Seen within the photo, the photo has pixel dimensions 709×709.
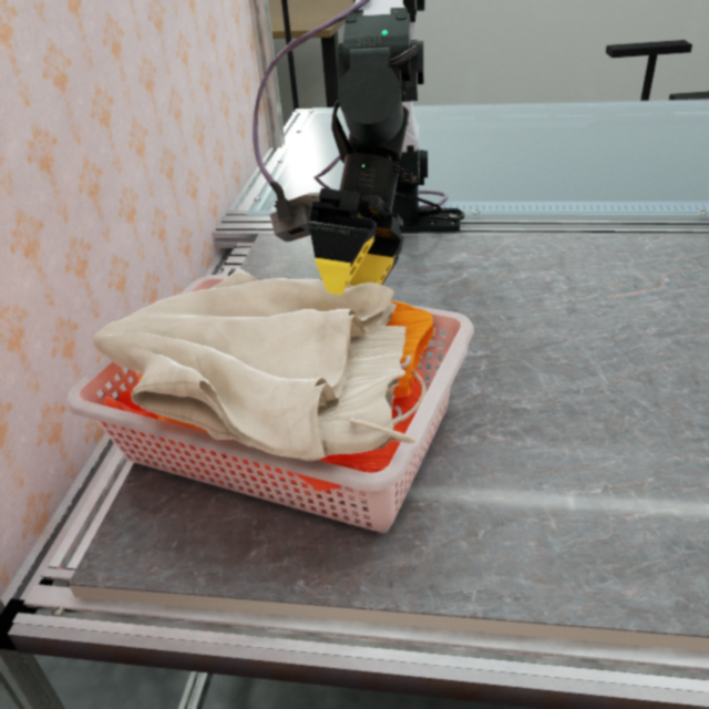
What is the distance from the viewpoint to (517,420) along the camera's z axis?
30.11 inches

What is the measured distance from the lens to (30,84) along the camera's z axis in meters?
0.702

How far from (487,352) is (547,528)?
0.277 metres

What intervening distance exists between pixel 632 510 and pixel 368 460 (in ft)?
0.817

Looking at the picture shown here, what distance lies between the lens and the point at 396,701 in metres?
1.314

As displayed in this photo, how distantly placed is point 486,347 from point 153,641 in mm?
505

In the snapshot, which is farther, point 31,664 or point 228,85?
point 228,85

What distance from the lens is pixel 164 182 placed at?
1017mm

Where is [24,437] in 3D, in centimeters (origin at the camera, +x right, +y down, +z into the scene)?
(-33.3, 8.3, 71.2)

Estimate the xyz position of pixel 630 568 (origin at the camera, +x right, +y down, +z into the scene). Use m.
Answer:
(0.236, 0.183, 0.603)

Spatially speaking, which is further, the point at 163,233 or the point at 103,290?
the point at 163,233

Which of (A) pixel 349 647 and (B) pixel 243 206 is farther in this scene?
(B) pixel 243 206

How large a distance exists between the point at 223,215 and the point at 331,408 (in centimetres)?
76.0

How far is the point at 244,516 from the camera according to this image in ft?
2.226

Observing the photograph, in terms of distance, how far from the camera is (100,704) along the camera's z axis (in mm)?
1347

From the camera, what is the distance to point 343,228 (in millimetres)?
659

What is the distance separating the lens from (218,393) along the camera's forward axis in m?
0.598
